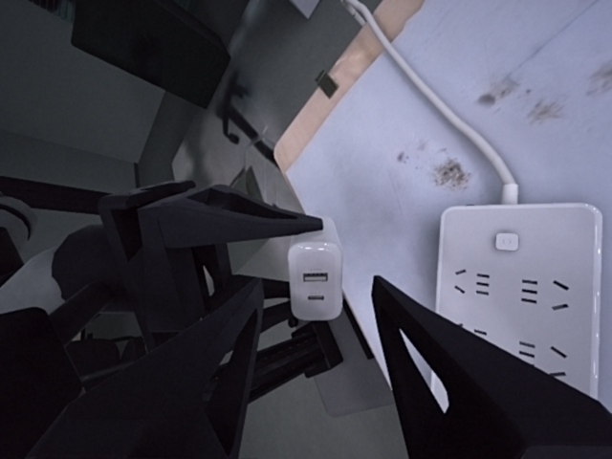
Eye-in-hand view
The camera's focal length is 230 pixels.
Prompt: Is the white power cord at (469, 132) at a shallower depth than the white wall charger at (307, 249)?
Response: No.

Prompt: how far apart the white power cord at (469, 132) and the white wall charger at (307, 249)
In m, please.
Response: 0.196 meters.

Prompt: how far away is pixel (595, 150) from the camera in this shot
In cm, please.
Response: 16.2 centimeters.

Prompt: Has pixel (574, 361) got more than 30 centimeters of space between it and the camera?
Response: No.

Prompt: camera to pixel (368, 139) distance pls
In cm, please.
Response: 28.1 centimeters.

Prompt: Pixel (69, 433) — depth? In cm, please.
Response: 3.9 centimeters.

